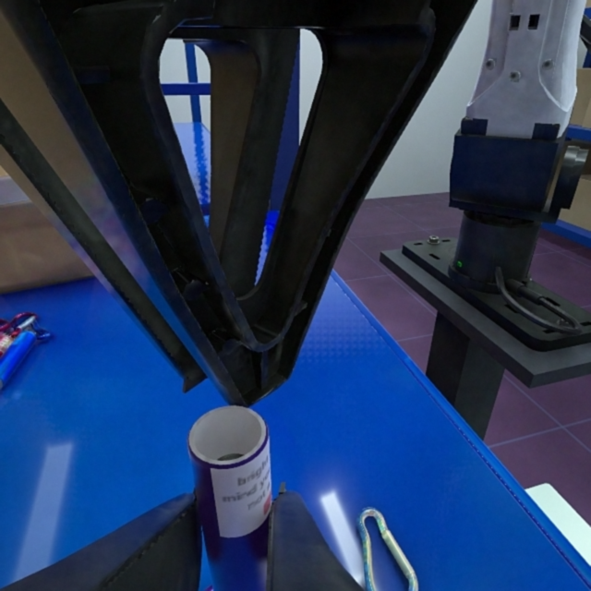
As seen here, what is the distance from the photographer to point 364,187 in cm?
6.8

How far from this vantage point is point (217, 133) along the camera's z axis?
0.267 feet

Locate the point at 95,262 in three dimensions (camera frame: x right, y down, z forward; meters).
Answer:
(-0.029, -0.005, 0.062)

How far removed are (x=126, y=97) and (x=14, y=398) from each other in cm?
31.1

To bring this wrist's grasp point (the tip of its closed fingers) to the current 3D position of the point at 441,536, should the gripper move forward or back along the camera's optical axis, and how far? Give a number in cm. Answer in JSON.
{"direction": "forward", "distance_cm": 11.6}

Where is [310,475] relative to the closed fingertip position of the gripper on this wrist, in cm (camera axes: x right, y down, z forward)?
(1.9, 5.3, 14.5)

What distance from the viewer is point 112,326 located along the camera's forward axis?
0.355 metres

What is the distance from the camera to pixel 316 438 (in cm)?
25.0

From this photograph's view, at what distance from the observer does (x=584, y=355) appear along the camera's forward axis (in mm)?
301

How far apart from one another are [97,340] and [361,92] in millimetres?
330

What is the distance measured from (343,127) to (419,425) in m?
0.233

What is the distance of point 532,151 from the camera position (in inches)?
11.13

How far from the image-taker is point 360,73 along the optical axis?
0.061m

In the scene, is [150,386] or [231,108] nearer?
[231,108]

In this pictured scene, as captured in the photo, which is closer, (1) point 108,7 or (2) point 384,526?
(1) point 108,7

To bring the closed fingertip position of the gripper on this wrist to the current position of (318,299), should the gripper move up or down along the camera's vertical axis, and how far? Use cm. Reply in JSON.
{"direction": "up", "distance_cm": 4.3}

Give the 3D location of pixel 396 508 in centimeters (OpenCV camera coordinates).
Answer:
(5.0, 10.6, 21.1)

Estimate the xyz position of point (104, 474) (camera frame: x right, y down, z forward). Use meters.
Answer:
(-0.103, 0.096, 0.227)

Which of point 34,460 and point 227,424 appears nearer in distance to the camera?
point 227,424

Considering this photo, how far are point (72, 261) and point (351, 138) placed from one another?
1.401 ft

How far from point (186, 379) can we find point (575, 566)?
0.207 meters

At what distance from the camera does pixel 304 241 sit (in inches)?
2.70

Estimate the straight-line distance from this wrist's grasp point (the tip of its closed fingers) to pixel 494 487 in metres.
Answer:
0.189

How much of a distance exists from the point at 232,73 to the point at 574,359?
0.314 meters

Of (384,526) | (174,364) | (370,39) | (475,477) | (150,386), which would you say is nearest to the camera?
(370,39)

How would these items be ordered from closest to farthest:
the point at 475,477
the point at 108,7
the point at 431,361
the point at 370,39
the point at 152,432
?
the point at 108,7 → the point at 370,39 → the point at 475,477 → the point at 152,432 → the point at 431,361

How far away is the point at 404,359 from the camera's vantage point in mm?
318
